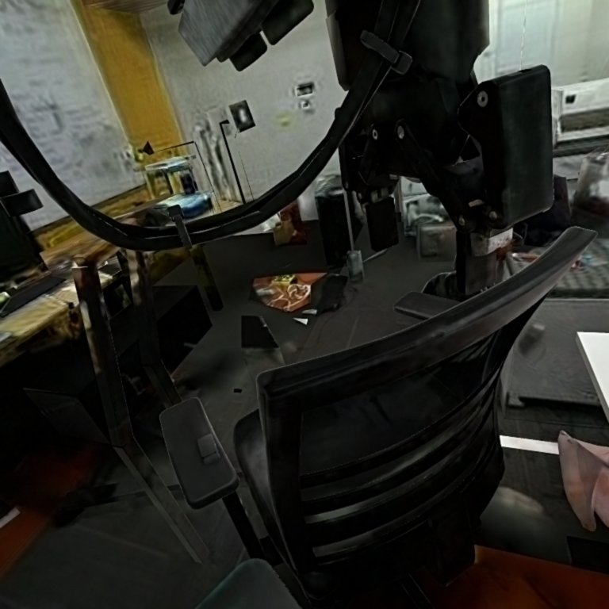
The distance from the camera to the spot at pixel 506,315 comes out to three hundred forty-four millimetres.
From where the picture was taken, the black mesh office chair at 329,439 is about four hundred sixty-two millimetres away.
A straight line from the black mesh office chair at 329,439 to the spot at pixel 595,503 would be three hundred five millimetres long.
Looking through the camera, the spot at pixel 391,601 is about one thousand twenty-two millimetres away.
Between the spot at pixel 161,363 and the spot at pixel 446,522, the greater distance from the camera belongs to the spot at pixel 161,363.
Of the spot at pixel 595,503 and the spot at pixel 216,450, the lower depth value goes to the spot at pixel 595,503.
